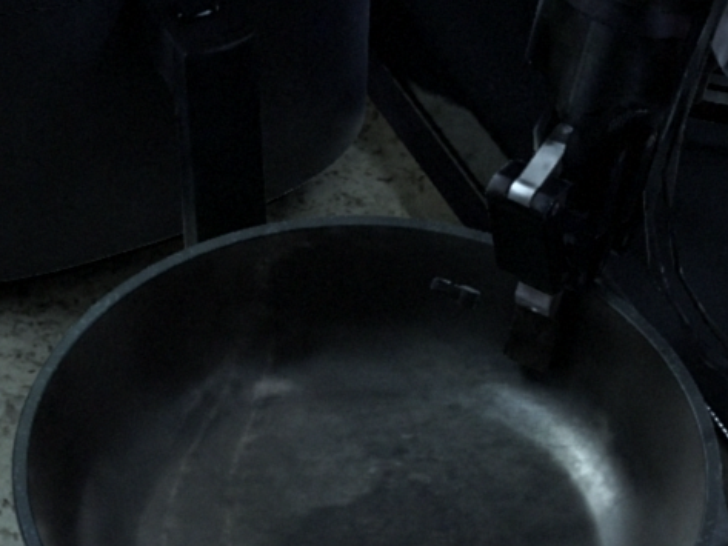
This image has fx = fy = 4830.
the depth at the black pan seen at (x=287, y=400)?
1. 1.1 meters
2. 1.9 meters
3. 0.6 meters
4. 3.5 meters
2. 1.9 meters
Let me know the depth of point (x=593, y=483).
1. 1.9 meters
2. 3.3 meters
1. 1.9 meters
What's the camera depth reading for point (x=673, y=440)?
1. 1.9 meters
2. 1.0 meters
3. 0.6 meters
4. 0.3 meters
1. 1.9 meters
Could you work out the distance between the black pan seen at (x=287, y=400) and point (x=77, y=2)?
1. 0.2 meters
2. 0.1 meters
1. 0.2 meters
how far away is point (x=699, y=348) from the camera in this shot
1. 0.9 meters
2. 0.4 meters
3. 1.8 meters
3. 1.8 meters
